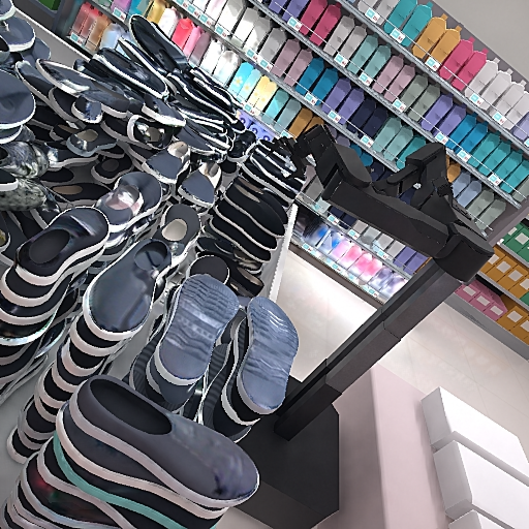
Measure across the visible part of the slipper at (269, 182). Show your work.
True span ≈ 25.5 cm
Endpoints: (241, 163), (294, 199)
Span in pixels = √((294 − 241)² + (199 − 163)²) = 64 px
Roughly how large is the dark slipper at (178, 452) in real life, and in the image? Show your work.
True span ≈ 25.9 cm
Endpoints: (72, 395), (254, 493)
Span in pixels = √((254 − 72)² + (493 − 395)²) = 207 px
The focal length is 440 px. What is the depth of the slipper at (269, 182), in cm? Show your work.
Depth = focal length × true span / span in pixels = 440 × 25.5 / 64 = 175.3 cm
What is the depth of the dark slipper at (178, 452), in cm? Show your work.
Depth = focal length × true span / span in pixels = 440 × 25.9 / 207 = 55.1 cm
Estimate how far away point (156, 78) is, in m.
1.626
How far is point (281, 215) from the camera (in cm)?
158.2
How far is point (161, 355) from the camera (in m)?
0.631
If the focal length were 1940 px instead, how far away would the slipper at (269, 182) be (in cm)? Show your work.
Depth = focal length × true span / span in pixels = 1940 × 25.5 / 64 = 773.0 cm
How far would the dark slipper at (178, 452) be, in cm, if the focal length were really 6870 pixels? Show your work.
Depth = focal length × true span / span in pixels = 6870 × 25.9 / 207 = 859.6 cm
